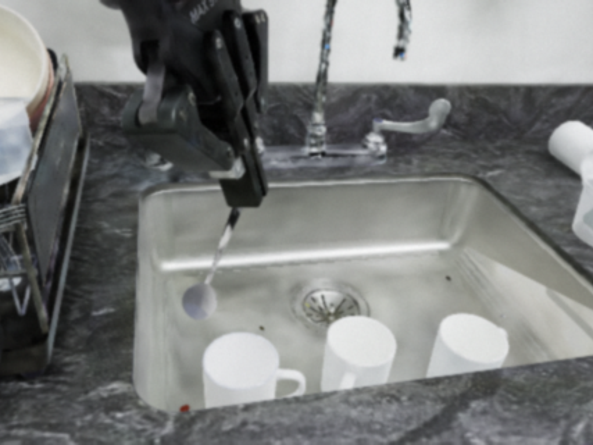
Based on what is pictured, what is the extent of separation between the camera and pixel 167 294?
749 millimetres

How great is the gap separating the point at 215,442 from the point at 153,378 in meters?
0.230

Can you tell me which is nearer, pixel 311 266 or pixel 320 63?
pixel 320 63

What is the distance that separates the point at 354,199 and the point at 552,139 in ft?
1.208

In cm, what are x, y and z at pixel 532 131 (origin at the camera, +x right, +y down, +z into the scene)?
(44.6, -17.2, 98.5)

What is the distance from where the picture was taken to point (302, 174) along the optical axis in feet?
2.589

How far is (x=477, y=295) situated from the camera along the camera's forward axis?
2.636ft

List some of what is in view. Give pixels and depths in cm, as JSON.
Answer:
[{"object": "utensil", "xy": [193, 298], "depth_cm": 40.2}, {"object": "sink drain strainer", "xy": [320, 305], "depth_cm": 79.0}, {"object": "faucet handle", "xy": [438, 117], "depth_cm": 79.9}]

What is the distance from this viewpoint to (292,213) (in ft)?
2.645

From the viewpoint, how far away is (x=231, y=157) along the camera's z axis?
26.4 cm

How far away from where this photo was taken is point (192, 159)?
9.81 inches

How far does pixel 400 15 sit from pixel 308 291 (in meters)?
0.408

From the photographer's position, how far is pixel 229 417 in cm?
41.6

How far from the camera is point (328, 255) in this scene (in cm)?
85.3

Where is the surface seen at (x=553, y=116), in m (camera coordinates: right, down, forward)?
(0.482, -0.199, 0.977)

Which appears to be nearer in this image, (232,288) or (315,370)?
(315,370)

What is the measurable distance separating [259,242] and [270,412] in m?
0.416

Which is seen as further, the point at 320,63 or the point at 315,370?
the point at 320,63
